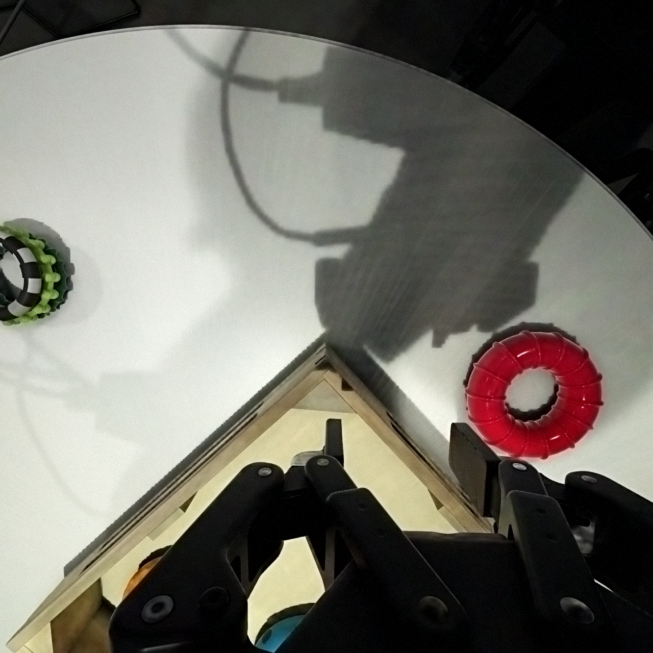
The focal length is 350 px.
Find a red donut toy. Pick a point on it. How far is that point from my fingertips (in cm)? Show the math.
Where the fingertips would meet: at (393, 432), depth ~ 16.2 cm
Red donut toy: at (577, 410), depth ~ 24.3 cm
Forward = object depth - fingertip depth = 24.3 - 16.2 = 8.1 cm
Right of the fingertips ~ 14.5 cm
Down from the fingertips ~ 0.9 cm
Straight-line distance = sqrt(forward**2 + right**2 + down**2) = sqrt(8.1**2 + 14.5**2 + 0.9**2) = 16.6 cm
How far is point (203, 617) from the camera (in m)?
0.062
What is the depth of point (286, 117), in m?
0.240
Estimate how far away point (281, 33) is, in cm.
23.3
